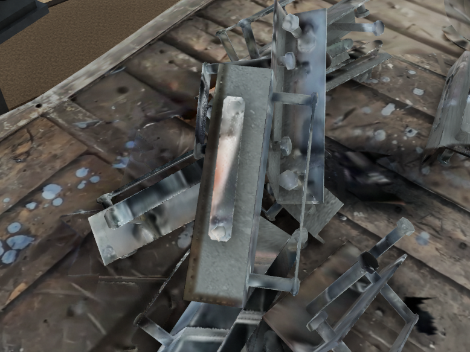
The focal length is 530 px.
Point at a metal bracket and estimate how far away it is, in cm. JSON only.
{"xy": [138, 223], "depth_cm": 41.4}
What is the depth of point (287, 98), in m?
0.390
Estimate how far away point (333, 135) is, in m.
0.552
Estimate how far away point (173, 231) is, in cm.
46.5
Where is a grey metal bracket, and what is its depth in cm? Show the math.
Position in the image: (222, 273)
Endpoints: (238, 307), (274, 76)
Apparent size = √((274 - 238)² + (307 - 76)²) = 234 px
Actual size ≈ 16.4 cm
Depth = focal length × actual size / apparent size = 530 × 16.4 / 234 = 37.1 cm
